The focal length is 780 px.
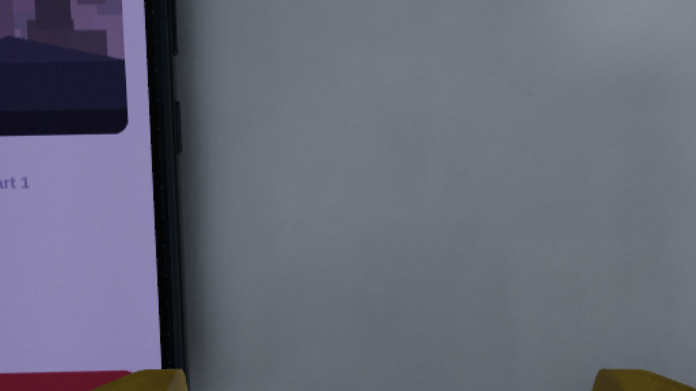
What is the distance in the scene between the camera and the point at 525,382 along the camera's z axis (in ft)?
0.51

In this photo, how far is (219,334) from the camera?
15.2 cm

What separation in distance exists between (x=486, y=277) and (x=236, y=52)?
0.07 metres

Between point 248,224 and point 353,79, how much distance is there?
34 mm

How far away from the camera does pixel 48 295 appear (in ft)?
0.47

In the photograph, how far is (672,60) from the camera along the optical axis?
0.15 metres

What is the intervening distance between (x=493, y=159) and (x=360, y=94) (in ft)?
0.09

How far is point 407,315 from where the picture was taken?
0.501 feet

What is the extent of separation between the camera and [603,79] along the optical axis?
0.15 meters

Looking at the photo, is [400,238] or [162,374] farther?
[400,238]

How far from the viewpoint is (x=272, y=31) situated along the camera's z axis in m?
0.14

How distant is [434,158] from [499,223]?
0.71 inches

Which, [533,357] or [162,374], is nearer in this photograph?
[162,374]

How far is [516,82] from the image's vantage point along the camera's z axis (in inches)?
5.80

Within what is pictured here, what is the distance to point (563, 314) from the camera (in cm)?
15.3

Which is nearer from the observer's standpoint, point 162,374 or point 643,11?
point 162,374

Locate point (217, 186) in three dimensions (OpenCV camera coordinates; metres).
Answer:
(-0.025, -0.002, 0.149)

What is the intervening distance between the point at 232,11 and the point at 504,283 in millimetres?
73

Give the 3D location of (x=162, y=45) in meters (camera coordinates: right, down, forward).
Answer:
(-0.033, -0.026, 0.136)

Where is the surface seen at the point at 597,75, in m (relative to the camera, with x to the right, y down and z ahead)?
(0.047, -0.023, 0.147)
